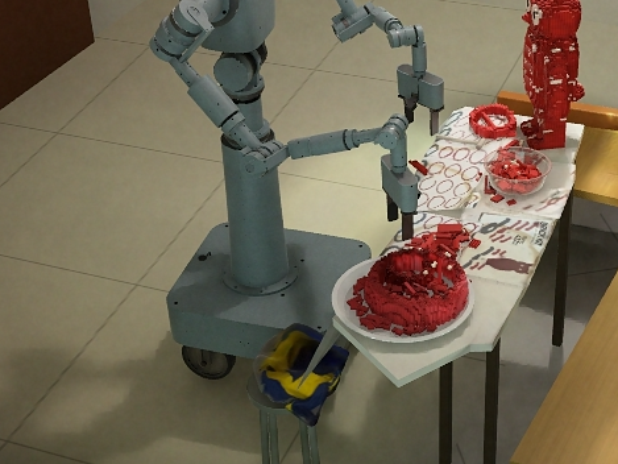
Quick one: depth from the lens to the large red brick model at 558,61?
The camera is 12.3 ft from the large red brick model at 558,61.
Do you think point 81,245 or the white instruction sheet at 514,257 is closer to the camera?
The white instruction sheet at 514,257 is closer to the camera.
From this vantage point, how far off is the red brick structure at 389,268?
11.3 ft, roughly.
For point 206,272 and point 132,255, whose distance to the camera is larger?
I think point 132,255.
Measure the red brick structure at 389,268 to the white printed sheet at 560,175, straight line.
I'd say 2.3 ft.
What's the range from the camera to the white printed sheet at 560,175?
The white printed sheet at 560,175 sits about 12.6 ft away.
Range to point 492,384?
12.2 ft, roughly.
